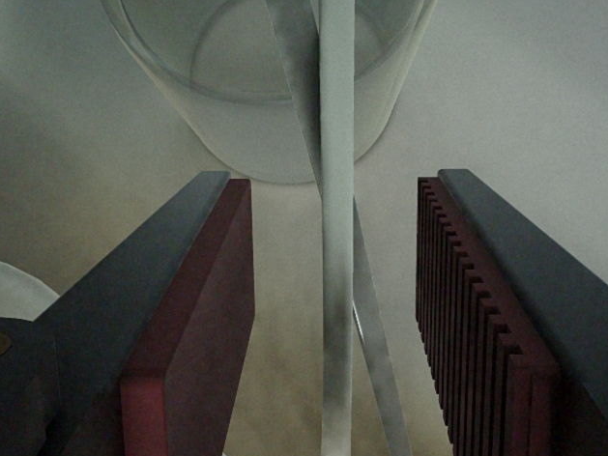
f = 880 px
What distance is there between the long steel spoon at (334,160) and point (306,426)? Report lengths in cm. Roughly is fine. Return JSON. Answer: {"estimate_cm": 13}
For this photo, is the long steel spoon at (334,160) or point (102,213) closer to the camera? Return JSON. Answer: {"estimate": "long steel spoon at (334,160)"}
Can you estimate how far point (262,206) is from point (102,213)? Report lengths in cm. Roughly is fine. Return JSON. Answer: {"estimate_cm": 5}
Distance from point (81,155) to point (119,41)? Report lengths in cm. Roughly is fine. Return JSON. Answer: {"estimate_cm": 4}
Is point (262,206) less than 10 centimeters from the camera? Return JSON. Answer: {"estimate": false}
How far is point (119,41) from me, looking through this camera? Report lengths in cm. Roughly is fine. Return JSON. Answer: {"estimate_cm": 30}
Camera distance of point (467,66)? Report lengths in cm. Roughly is fine. Return JSON. Answer: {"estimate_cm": 29}
depth of point (306,426)
Report lengths in cm. Roughly is fine. Return JSON. Answer: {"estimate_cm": 28}
